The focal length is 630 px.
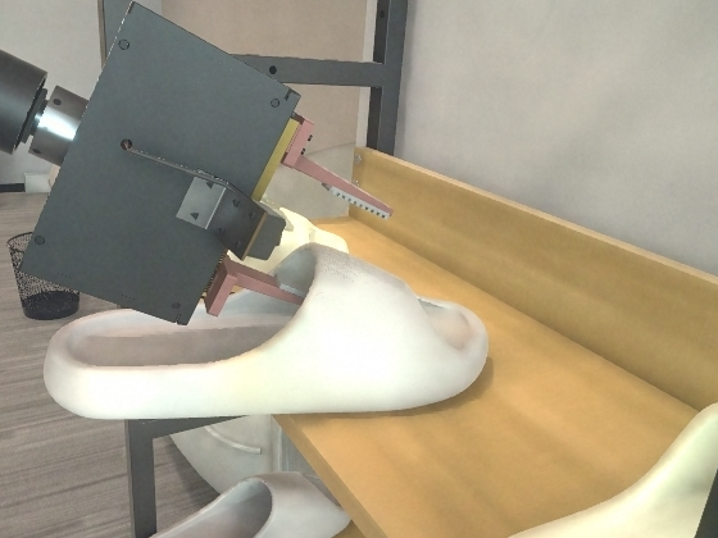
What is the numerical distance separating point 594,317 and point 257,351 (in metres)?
0.25

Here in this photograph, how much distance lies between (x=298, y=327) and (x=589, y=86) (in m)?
0.32

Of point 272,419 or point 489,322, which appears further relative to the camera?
point 272,419

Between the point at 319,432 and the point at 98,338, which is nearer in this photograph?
the point at 319,432

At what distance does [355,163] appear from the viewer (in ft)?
2.35

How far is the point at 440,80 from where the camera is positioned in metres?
0.65

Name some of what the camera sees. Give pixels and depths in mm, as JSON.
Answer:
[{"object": "pale grey slipper", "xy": [345, 342], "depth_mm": 348}]

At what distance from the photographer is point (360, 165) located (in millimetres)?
707

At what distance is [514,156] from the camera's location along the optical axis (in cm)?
57.4

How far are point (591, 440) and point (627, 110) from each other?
0.25 m

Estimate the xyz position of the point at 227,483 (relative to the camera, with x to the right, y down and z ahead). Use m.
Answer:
(-0.255, 0.417, 1.226)

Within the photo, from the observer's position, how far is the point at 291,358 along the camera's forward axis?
341 millimetres

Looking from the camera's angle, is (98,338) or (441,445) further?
(98,338)

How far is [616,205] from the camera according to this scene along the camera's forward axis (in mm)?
490

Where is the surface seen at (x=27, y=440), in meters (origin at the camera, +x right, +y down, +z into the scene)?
(-0.852, 0.440, 1.628)

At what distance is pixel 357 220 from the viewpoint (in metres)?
0.72

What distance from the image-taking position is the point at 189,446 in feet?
4.28

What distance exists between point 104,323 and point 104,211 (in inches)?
3.87
